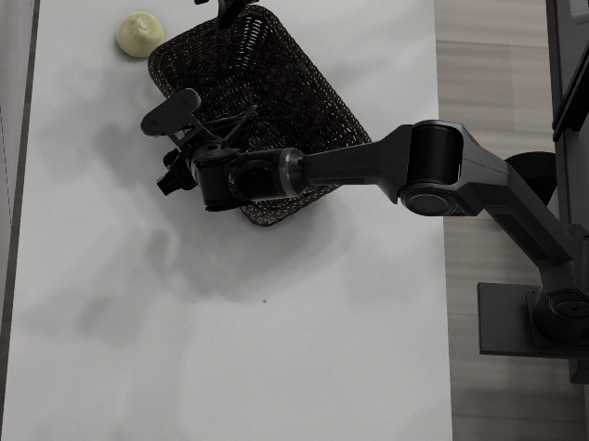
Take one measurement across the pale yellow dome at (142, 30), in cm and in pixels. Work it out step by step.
True size ≈ 6.3 cm
Edges: (122, 49), (155, 19)
Size in the image = √((155 − 122)² + (49 − 19)²) = 45 px
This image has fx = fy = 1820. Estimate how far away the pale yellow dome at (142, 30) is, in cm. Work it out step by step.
Depth = focal length × true size ÷ size in the image = 1820 × 6.3 ÷ 45 = 254.8 cm
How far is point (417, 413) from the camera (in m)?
2.31
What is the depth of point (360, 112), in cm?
251.7
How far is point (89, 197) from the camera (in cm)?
242.2
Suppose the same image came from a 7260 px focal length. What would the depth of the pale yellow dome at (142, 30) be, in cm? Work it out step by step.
Depth = focal length × true size ÷ size in the image = 7260 × 6.3 ÷ 45 = 1016.4 cm
